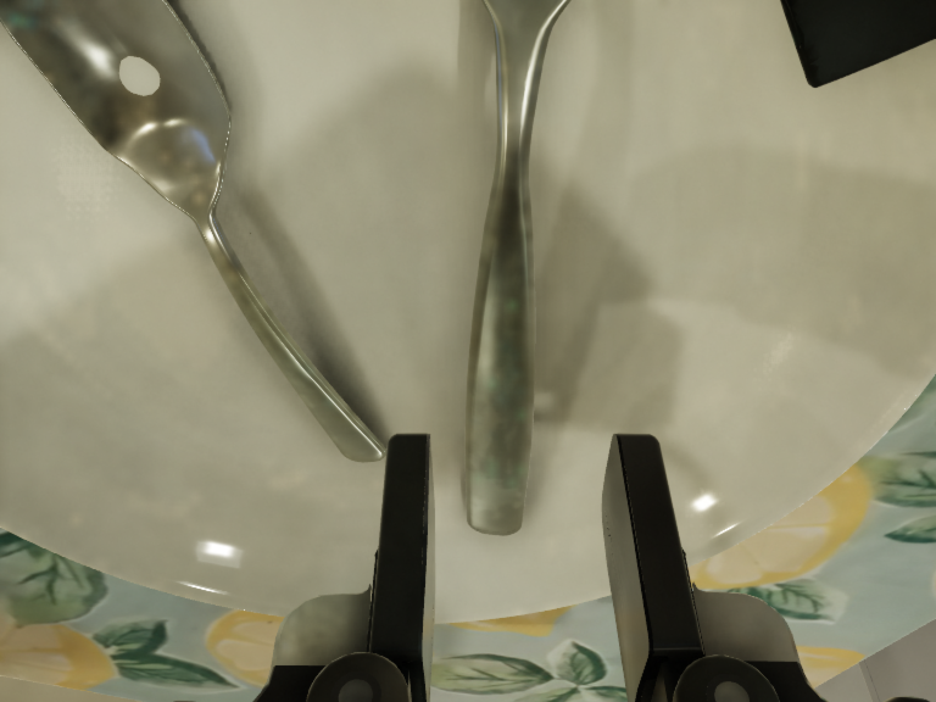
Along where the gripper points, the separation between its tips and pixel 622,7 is 4.7 cm.
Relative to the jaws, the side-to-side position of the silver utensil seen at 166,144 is 6.2 cm left.
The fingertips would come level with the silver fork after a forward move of 3.1 cm.
